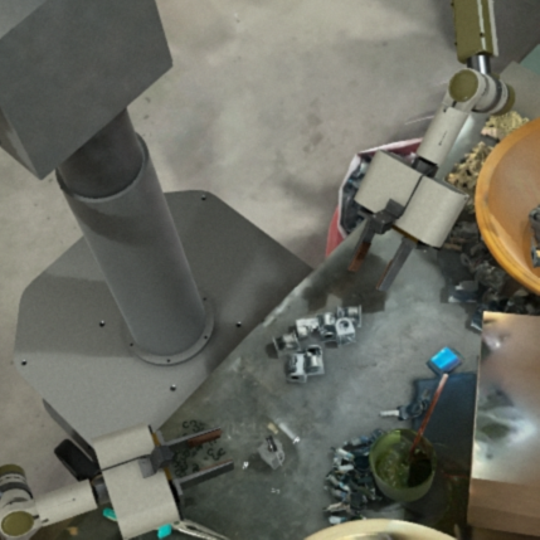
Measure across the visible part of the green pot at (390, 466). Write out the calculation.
Real span: about 10.1 cm
Opposite edges: (392, 429), (415, 499)
Apparent span = sqrt((415 - 392)^2 + (499 - 429)^2) = 74 px
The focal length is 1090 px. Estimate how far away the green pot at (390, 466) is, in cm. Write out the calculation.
Depth = focal length * real span / apparent span = 1090 * 10.1 / 74 = 148.8 cm
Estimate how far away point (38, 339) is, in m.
2.29
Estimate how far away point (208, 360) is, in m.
2.18
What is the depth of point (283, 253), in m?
2.27
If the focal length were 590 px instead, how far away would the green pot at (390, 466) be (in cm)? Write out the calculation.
Depth = focal length * real span / apparent span = 590 * 10.1 / 74 = 80.5 cm
